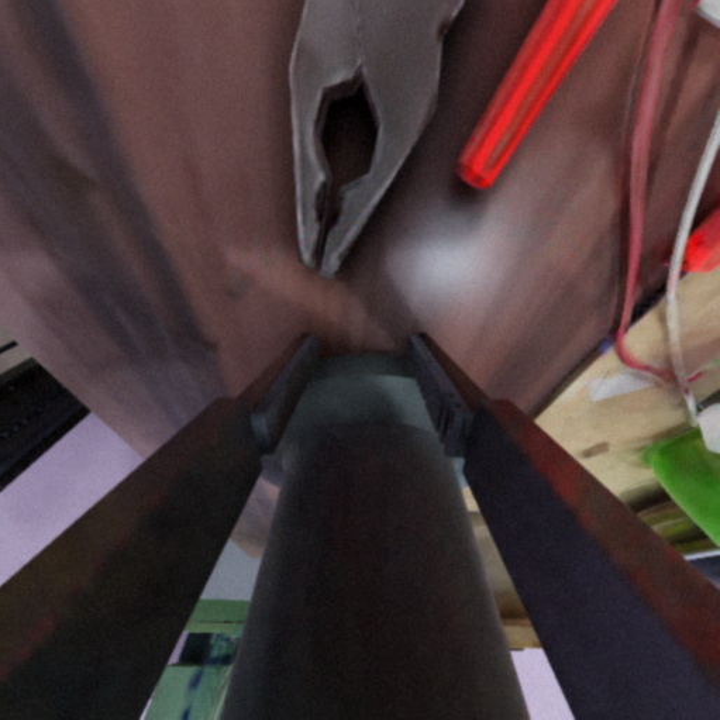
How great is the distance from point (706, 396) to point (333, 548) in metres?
0.191

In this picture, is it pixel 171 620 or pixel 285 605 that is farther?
pixel 285 605

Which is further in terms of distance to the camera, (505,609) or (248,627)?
(505,609)

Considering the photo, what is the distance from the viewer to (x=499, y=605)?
212 mm

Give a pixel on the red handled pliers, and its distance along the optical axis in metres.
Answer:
(531,69), 0.045 metres

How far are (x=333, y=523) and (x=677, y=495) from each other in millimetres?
204

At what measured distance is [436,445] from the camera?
0.111m

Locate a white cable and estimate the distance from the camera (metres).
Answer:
[678, 368], 0.099 metres

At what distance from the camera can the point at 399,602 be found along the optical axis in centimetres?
6.4

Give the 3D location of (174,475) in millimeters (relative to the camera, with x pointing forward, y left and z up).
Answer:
(28, 24, -15)

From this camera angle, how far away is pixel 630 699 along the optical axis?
0.019 meters

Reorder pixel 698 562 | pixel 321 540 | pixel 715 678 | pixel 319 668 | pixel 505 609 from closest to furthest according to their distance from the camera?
1. pixel 715 678
2. pixel 319 668
3. pixel 321 540
4. pixel 698 562
5. pixel 505 609

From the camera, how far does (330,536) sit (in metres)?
0.077

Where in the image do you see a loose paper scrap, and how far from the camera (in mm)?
[626, 385], 107 mm

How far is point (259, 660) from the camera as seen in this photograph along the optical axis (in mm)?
64

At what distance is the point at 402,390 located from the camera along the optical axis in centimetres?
9.7

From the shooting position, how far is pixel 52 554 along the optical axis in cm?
2.0

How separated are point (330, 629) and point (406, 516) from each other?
36 mm

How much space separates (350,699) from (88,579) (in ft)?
0.237

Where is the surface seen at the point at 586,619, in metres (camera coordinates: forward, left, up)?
(0.022, -0.022, -0.026)
